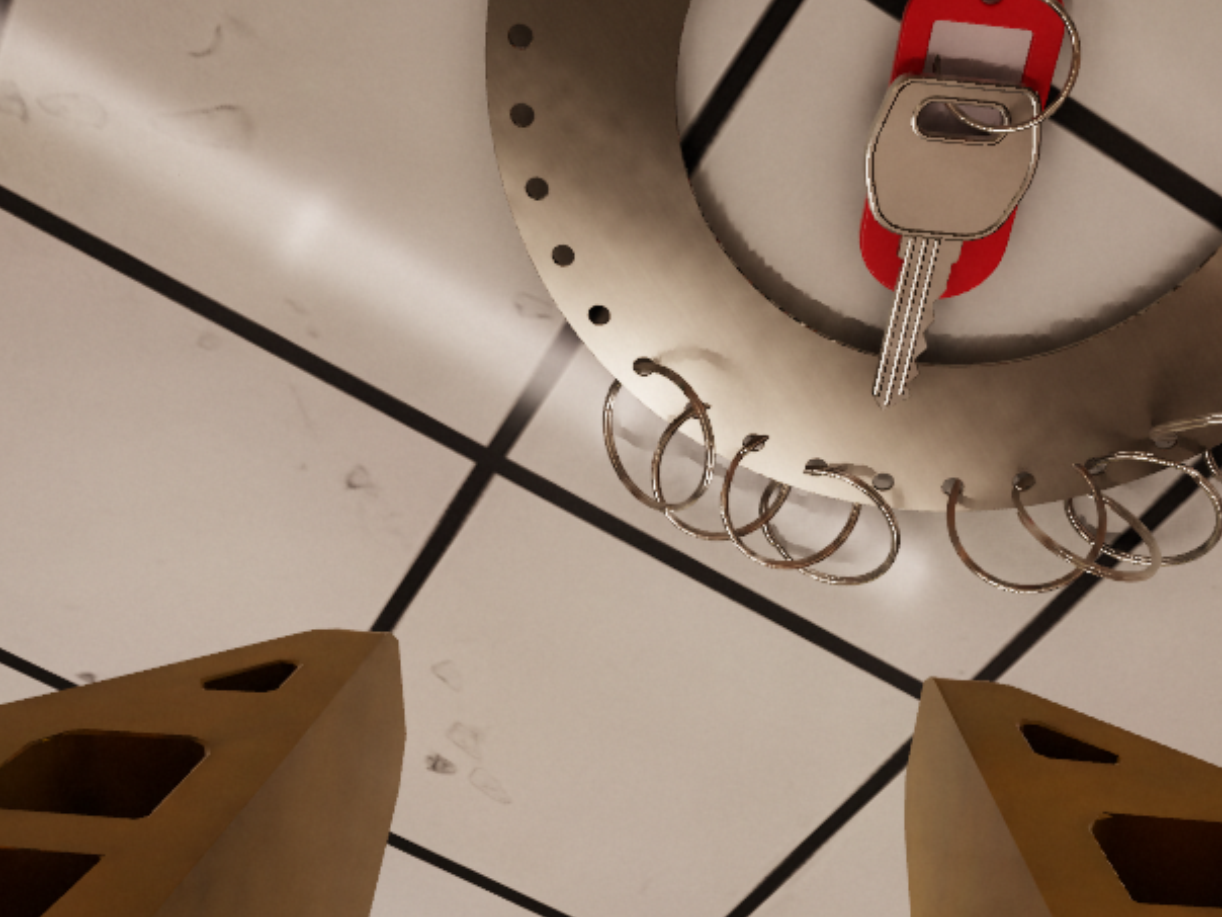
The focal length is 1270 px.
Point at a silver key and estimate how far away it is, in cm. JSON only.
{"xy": [955, 104], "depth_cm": 17.5}
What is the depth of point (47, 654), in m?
0.258
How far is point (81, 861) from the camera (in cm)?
6.1
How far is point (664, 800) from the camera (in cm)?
26.1
